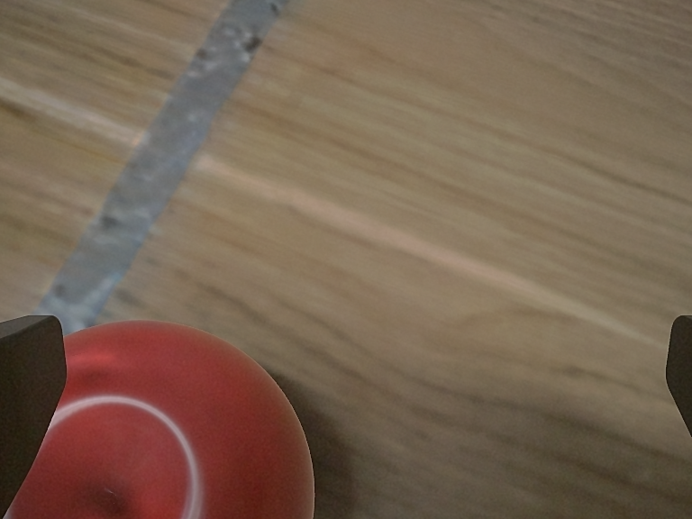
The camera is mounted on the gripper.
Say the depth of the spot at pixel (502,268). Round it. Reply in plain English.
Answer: The spot at pixel (502,268) appears at a camera distance of 23 centimetres.
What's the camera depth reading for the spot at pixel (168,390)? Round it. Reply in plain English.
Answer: The distance between the lens and the spot at pixel (168,390) is 14 centimetres.
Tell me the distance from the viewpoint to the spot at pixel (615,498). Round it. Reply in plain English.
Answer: The camera is separated from the spot at pixel (615,498) by 20 centimetres.
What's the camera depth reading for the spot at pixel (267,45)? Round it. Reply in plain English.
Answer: The range from the camera to the spot at pixel (267,45) is 26 centimetres.
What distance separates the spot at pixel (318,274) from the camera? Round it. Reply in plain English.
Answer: From the lens, the spot at pixel (318,274) is about 23 centimetres away.
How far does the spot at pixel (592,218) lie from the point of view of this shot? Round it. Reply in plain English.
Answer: The estimated depth of the spot at pixel (592,218) from the camera is 23 centimetres.
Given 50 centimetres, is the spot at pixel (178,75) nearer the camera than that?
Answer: yes
